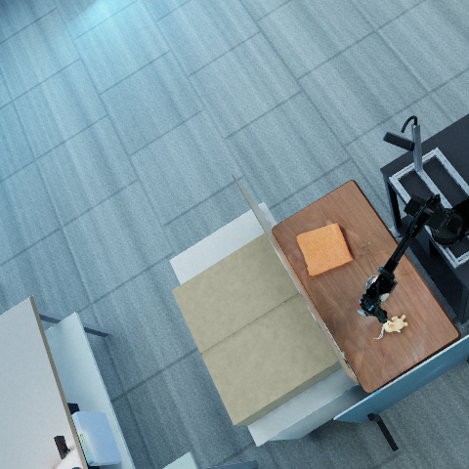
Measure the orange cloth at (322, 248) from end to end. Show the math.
Real size ≈ 14.5 cm
Opposite edges: (303, 256), (344, 241)
Size in pixels = √((344 - 303)² + (256 - 241)²) = 44 px
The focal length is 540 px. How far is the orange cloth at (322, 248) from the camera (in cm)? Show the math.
Distance = focal length × real size / size in pixels = 540 × 14.5 / 44 = 178.0 cm
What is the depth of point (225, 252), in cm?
199.9
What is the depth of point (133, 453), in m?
2.42
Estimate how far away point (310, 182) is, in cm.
268.4
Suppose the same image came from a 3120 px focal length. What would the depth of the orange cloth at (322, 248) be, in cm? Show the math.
Distance = focal length × real size / size in pixels = 3120 × 14.5 / 44 = 1028.2 cm
